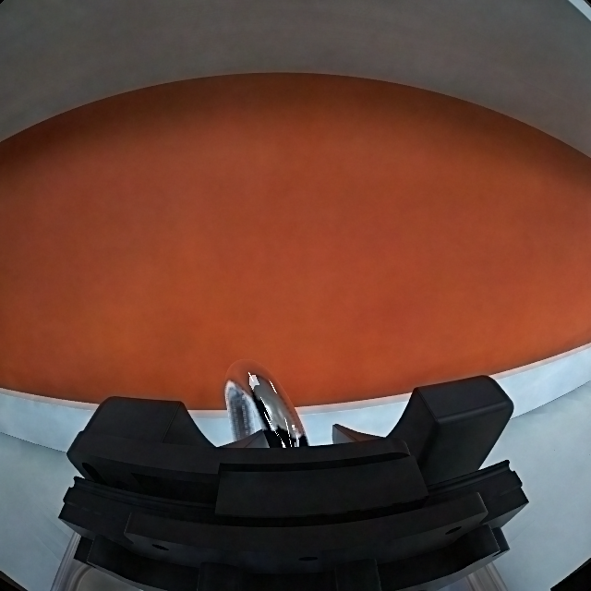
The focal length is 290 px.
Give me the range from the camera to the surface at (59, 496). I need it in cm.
23.0 centimeters

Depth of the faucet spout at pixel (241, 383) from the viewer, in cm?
14.8 centimeters

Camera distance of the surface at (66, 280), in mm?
258 millimeters

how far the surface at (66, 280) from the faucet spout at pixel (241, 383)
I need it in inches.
10.6 inches

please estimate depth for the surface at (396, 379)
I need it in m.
0.332 meters

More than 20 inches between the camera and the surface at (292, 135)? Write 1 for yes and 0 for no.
0

